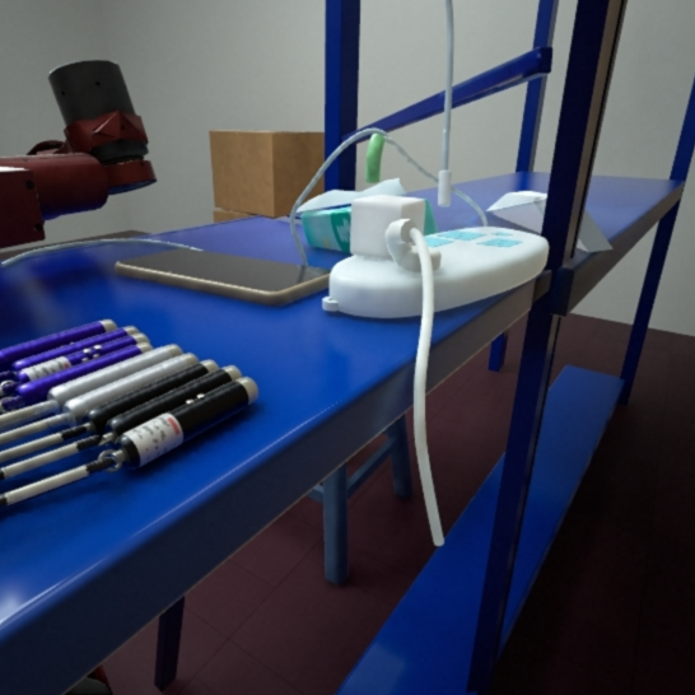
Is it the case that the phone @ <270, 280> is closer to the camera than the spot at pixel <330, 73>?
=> yes
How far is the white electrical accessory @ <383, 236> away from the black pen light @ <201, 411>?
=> As the crow flies, the white electrical accessory @ <383, 236> to the black pen light @ <201, 411> is 0.207m.
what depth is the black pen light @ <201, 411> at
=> The black pen light @ <201, 411> sits 0.202m from the camera.
